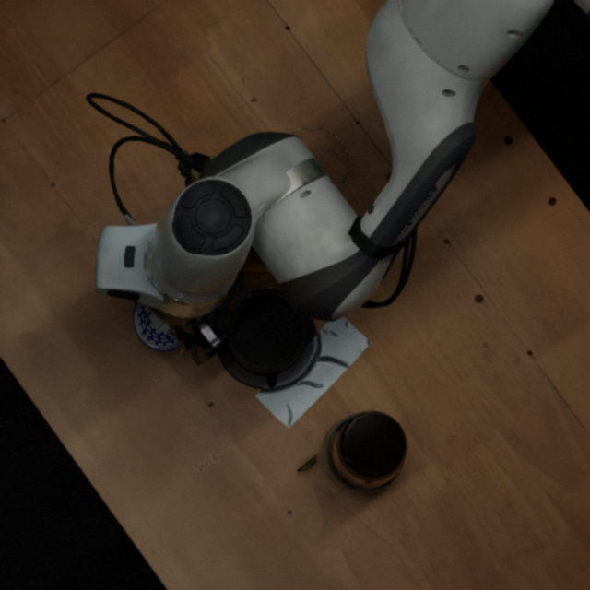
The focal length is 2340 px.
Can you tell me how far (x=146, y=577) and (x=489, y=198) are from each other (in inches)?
39.85

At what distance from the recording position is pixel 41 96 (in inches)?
97.80

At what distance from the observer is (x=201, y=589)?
2404 mm

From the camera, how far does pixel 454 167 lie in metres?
2.052

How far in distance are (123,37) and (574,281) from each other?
546 millimetres

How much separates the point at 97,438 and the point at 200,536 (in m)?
0.148

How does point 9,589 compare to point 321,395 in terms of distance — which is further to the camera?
point 9,589

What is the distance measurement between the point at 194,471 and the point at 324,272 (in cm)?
40.1

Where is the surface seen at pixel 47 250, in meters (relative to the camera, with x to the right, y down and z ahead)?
(-0.260, -0.047, 2.457)

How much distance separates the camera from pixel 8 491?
3.272m

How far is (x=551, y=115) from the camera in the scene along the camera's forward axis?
10.749ft

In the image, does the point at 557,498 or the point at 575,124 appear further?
the point at 575,124

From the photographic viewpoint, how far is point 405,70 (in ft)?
6.480

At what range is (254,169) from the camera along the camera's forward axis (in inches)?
82.90

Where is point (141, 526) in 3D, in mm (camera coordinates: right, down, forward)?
(-159, 239, 2412)

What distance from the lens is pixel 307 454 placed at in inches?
95.64
